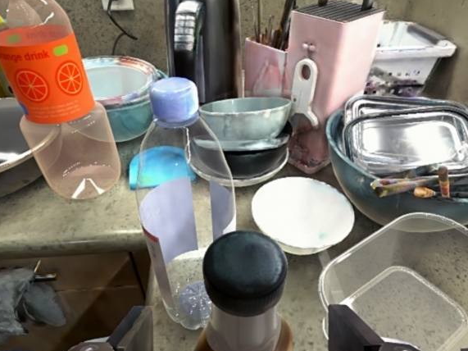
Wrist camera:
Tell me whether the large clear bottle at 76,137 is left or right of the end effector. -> Left.
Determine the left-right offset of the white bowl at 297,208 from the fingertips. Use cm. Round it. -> Right: 9 centimeters.
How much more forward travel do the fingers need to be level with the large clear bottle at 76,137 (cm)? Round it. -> 30 centimeters.
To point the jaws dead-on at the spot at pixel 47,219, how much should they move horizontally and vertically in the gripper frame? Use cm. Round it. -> Left: 28 centimeters, then up: 2 centimeters.
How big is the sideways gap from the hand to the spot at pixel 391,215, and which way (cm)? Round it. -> Right: 19 centimeters.
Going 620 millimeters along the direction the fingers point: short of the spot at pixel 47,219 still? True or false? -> False.
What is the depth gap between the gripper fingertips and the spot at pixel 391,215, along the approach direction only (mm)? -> 260 millimeters.
